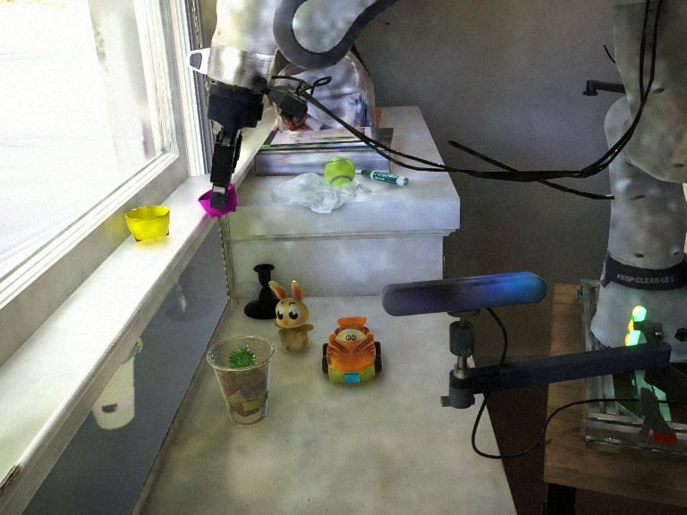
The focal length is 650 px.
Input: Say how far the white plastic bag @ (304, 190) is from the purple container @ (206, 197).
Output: 33.1 centimeters
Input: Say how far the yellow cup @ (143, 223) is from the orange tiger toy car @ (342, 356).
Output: 37.7 centimeters
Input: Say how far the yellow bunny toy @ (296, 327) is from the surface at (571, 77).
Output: 152.5 centimeters
